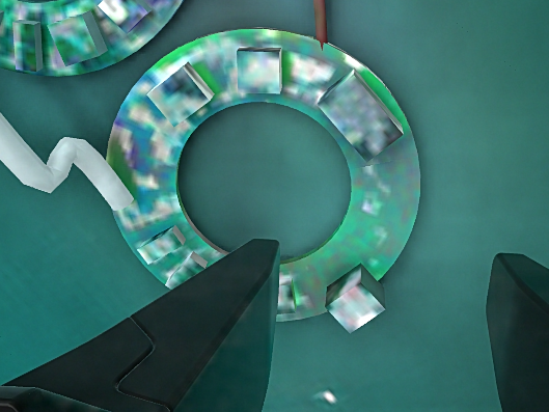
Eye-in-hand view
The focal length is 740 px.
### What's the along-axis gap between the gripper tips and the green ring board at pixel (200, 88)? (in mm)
25 millimetres

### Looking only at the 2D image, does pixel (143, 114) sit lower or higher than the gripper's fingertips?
higher

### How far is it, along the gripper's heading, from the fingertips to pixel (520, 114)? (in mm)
31 millimetres

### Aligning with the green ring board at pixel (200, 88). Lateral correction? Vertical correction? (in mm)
left by 31 millimetres, up by 23 millimetres

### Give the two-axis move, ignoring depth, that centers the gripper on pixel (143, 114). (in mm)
left by 42 millimetres, up by 17 millimetres

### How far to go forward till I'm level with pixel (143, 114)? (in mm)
30 millimetres

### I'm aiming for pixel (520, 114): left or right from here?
right

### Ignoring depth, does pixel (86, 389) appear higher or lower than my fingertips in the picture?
lower

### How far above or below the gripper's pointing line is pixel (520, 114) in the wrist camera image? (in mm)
up by 17 millimetres

